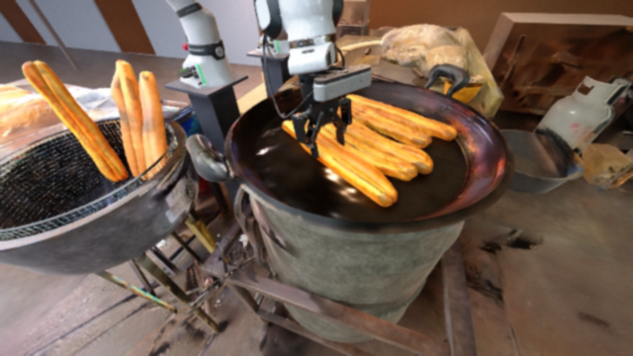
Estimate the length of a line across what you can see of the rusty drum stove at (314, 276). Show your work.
Real size ~ 66.2 cm
Endpoints: (204, 264), (468, 295)
Size in pixels = sqrt((468 - 204)**2 + (295 - 264)**2) = 266 px
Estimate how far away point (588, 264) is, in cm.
119.6
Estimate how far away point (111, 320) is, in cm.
104.5
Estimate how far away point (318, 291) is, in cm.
53.4
